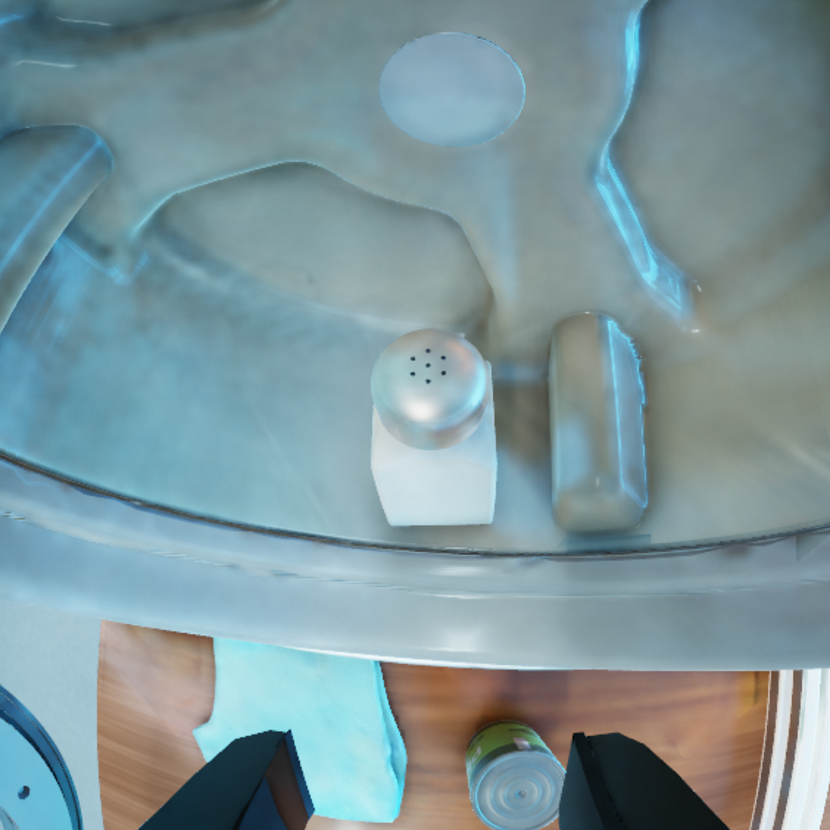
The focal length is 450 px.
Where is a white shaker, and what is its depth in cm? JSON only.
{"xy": [427, 403], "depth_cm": 8.5}
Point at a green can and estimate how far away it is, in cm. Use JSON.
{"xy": [495, 755], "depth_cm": 17.1}
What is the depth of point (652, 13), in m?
0.053
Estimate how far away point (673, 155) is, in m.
0.088
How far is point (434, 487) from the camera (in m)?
0.114
